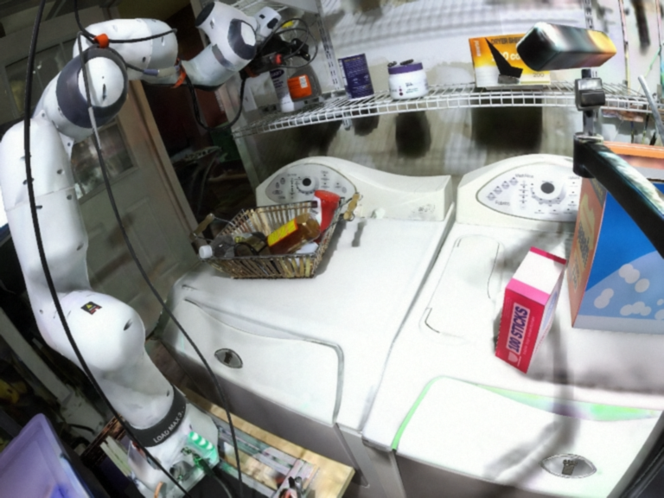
| Euclidean distance the white jar located at (415,86) to the slatted basket located at (303,272) | 526 mm |
| true distance the spot at (332,184) to the yellow-labeled bottle located at (300,231) | 282 mm |
| the white jar located at (415,86) depth from viewpoint | 735 mm |
| extra camera distance the dark blue canister located at (356,88) compared to the spot at (456,377) | 424 mm |
| farther one between the spot at (116,246) and the yellow-labeled bottle located at (300,231) | the spot at (116,246) |
